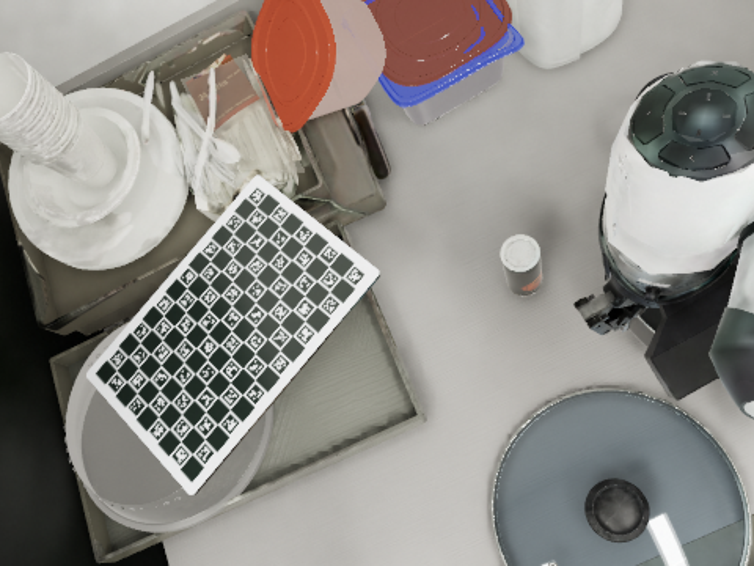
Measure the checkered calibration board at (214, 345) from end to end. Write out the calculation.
Physical size ≈ 30.1 cm
Edges: (138, 436), (319, 223)
Size in pixels = √((319 - 138)² + (436 - 223)²) = 280 px
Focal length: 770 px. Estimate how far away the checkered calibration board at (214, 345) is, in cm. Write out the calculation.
Depth = focal length × physical size / size in pixels = 770 × 30.1 / 280 = 82.8 cm
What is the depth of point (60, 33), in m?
0.93
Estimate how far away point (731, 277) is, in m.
0.53
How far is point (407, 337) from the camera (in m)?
0.89
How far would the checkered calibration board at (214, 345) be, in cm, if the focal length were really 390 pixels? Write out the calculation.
Depth = focal length × physical size / size in pixels = 390 × 30.1 / 280 = 41.9 cm
